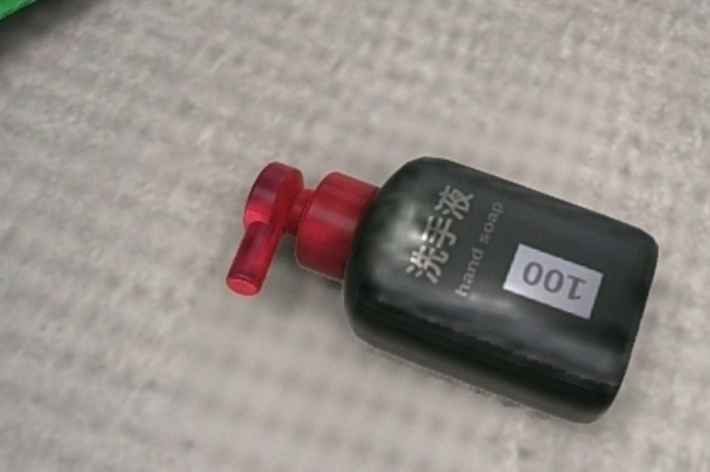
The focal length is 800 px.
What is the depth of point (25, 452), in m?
0.196
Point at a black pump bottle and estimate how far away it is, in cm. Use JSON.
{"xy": [506, 293], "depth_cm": 18.5}
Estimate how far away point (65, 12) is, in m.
0.257
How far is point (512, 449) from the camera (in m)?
0.204
